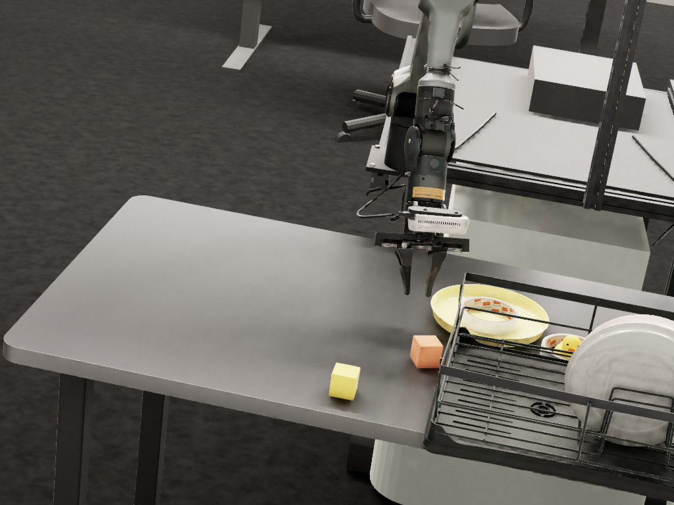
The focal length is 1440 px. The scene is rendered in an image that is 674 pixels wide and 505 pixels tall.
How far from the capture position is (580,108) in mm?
2932

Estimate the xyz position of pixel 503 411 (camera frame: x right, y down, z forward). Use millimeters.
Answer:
(226, 217, 1955)

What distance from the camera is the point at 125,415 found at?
3060mm

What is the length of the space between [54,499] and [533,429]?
2.381 ft

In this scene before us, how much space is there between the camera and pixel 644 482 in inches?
71.90

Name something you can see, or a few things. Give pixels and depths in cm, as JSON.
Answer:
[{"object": "orange cube", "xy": [426, 348], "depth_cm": 205.0}, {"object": "black dish rack", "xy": [536, 288], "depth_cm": 205.9}, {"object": "yellow cube", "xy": [348, 387], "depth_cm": 194.7}, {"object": "white tape roll", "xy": [471, 321], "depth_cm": 218.2}]

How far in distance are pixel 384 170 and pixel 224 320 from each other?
474mm

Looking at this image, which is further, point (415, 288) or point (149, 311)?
point (415, 288)

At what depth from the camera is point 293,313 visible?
7.119 feet

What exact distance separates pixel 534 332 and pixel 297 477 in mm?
885

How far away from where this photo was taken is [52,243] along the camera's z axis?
3.788 metres

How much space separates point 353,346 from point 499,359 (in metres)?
0.214

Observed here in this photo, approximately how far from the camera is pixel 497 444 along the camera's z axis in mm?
1839

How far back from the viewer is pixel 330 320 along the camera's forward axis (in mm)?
2163

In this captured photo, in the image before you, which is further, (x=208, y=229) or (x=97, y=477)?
(x=97, y=477)

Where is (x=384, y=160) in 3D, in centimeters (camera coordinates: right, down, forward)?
(8.2, -15.8, 247.2)

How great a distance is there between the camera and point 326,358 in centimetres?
205.3

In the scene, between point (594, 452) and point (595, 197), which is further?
point (595, 197)
